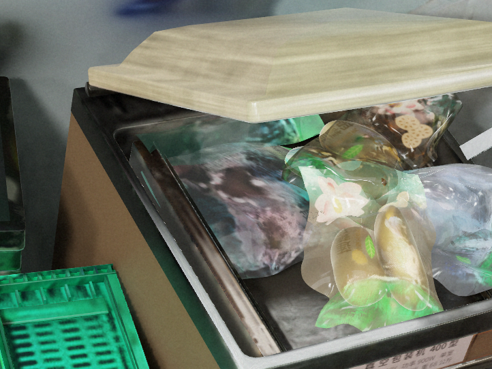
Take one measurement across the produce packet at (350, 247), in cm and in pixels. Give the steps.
Real span ≈ 16.8 cm
Endpoints: (304, 249), (432, 246)
Span in the image = √((432 - 304)² + (249 - 246)²) = 128 px
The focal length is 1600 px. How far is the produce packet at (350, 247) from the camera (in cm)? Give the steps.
Distance = focal length × real span / span in the image = 1600 × 16.8 / 128 = 210.0 cm
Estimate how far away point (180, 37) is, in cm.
205.6
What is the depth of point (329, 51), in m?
1.836
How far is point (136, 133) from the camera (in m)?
2.164
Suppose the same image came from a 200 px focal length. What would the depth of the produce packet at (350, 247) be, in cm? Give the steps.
Distance = focal length × real span / span in the image = 200 × 16.8 / 128 = 26.2 cm
